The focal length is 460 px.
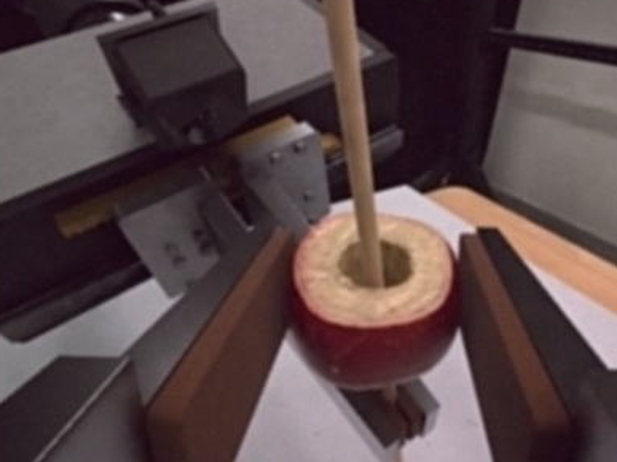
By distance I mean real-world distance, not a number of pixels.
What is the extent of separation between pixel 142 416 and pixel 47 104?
141 mm

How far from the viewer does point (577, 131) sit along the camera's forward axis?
1.387 meters

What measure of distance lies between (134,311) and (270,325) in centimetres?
37.0

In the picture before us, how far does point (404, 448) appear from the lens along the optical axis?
26.6 cm

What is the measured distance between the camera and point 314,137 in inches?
5.49

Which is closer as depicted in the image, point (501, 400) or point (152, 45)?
point (501, 400)

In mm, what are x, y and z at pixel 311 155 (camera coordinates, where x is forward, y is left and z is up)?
(143, -2, 23)

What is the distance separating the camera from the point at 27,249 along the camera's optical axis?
0.134 m

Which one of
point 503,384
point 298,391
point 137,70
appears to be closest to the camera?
point 503,384

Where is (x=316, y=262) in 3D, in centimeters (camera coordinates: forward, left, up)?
(7.3, -0.2, -0.5)

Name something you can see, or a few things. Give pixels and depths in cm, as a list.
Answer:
- red cored fruit (357, 354): 6.6 cm
- pale wooden skewer (337, 5): 4.1 cm

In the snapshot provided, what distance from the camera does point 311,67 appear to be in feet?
0.507

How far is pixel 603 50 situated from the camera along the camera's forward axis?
964mm

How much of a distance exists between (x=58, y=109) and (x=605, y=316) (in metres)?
0.380

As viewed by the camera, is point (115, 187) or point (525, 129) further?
point (525, 129)

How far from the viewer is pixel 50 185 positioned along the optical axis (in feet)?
0.428

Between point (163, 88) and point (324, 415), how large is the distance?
0.242 meters

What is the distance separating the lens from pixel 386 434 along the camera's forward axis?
91 mm
